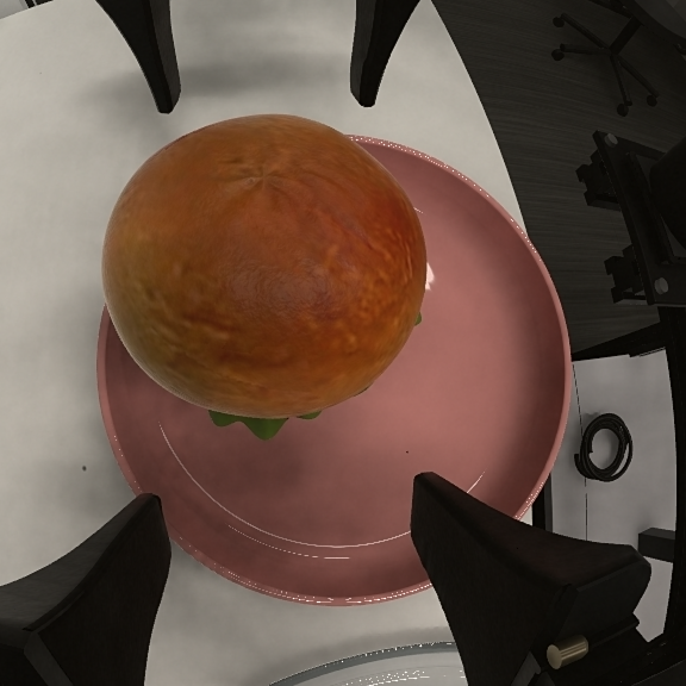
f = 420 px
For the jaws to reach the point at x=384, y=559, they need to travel 42 millimetres to the right, 54 millimetres down and 34 millimetres forward.
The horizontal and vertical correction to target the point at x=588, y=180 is 214 millimetres to the right and 131 millimetres up.
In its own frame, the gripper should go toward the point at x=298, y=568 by 5 millimetres to the right and 54 millimetres down.
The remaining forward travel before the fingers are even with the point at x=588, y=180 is 132 millimetres.
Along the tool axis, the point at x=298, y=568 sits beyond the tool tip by 31 millimetres.
